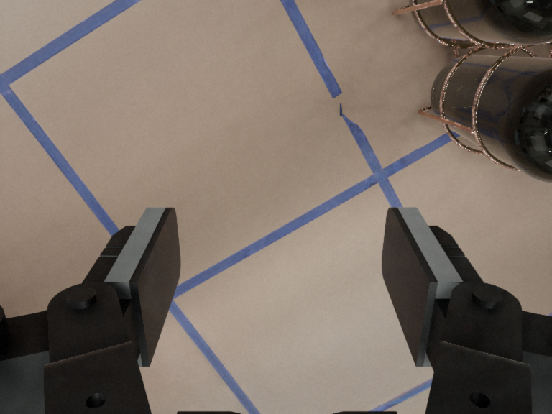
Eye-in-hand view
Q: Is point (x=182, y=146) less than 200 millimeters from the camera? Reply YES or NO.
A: NO
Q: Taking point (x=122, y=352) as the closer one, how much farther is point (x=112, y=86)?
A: About 343 millimeters further away.
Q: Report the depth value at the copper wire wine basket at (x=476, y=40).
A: Looks like 309 millimeters.
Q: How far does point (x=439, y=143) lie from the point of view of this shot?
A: Point (x=439, y=143) sits about 448 millimeters away.
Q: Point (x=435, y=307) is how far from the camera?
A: 97 millimeters or so.
